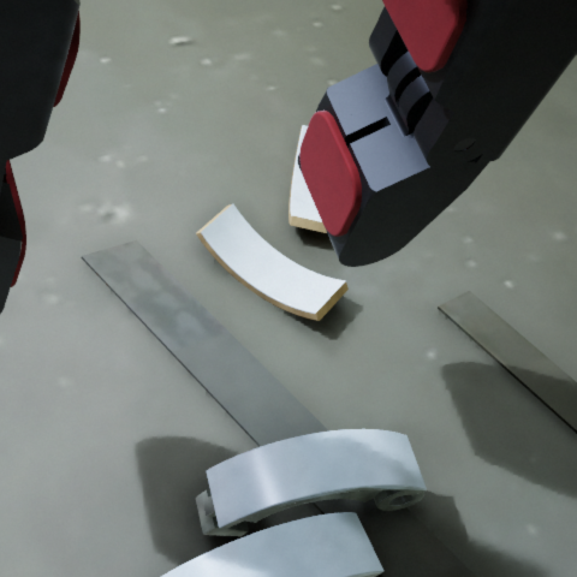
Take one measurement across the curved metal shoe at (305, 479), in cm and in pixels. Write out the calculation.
Actual span: about 7.5 cm
Edges: (196, 498), (415, 461)
Span in the image = sqrt((415 - 196)^2 + (498 - 461)^2) = 222 px
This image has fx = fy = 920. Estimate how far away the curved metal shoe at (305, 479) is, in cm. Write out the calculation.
Depth = focal length * actual span / span in the image = 920 * 7.5 / 222 = 31.1 cm
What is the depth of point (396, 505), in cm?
32.6
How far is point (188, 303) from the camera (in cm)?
37.1
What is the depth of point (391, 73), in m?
0.252
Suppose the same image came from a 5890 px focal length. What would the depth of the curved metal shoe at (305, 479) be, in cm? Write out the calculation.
Depth = focal length * actual span / span in the image = 5890 * 7.5 / 222 = 199.0 cm
